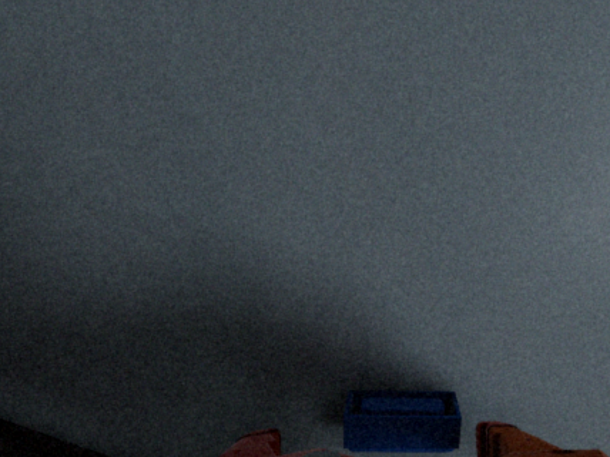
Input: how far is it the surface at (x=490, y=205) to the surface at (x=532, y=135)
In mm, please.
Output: 21 mm
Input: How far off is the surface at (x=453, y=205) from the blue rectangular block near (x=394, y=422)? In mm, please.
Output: 61 mm
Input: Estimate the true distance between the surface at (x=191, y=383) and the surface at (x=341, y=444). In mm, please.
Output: 47 mm
